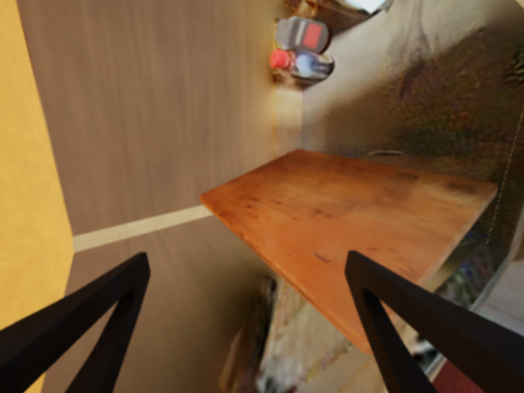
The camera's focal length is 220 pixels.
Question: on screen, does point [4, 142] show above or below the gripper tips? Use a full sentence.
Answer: Point [4, 142] appears above the gripper tips in the shot.

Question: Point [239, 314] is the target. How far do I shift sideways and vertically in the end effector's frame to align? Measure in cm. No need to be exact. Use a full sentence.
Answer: Aligning the claw with point [239, 314] in the end effector's frame takes 1 cm to the left and 18 cm down.

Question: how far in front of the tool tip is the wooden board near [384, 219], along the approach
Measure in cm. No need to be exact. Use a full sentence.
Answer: The approach-axis offset between the TCP and the wooden board near [384, 219] is 18 cm.

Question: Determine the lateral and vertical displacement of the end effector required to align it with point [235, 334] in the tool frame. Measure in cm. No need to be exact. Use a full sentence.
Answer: The sideways and vertical offset from the gripper's axis to point [235, 334] is 1 cm to the left and 18 cm down.

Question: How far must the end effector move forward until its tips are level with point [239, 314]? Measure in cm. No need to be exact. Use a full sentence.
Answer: The axial distance from the jaws to point [239, 314] is 10 cm.

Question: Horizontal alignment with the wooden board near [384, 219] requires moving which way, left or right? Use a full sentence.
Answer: From the hand's current position, the wooden board near [384, 219] is to the right.

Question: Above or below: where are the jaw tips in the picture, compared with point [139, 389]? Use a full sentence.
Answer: In the picture, the jaw tips are above point [139, 389].

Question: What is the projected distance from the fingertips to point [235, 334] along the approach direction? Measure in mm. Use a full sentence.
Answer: The forward distance from the fingertips along the gripper's pointing direction to point [235, 334] is 74 mm.

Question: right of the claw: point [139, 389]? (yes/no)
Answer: no

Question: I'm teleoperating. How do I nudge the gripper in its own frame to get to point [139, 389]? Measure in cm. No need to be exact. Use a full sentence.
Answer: Using the gripper's own axes, the move from the fingertips to point [139, 389] is 9 cm to the left, 17 cm down and 3 cm forward.

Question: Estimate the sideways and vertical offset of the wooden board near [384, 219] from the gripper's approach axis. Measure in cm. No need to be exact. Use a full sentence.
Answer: The sideways and vertical offset from the gripper's axis to the wooden board near [384, 219] is 20 cm to the right and 10 cm down.

